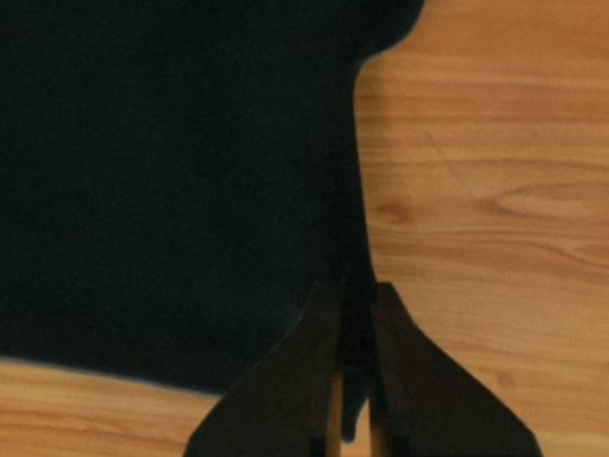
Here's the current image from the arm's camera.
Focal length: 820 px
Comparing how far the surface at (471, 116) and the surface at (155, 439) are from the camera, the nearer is the surface at (471, 116).
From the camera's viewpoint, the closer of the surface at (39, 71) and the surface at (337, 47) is the surface at (337, 47).
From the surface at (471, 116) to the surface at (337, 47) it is 2 inches.
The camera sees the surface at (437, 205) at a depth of 9 inches.
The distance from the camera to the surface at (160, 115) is 9 inches.
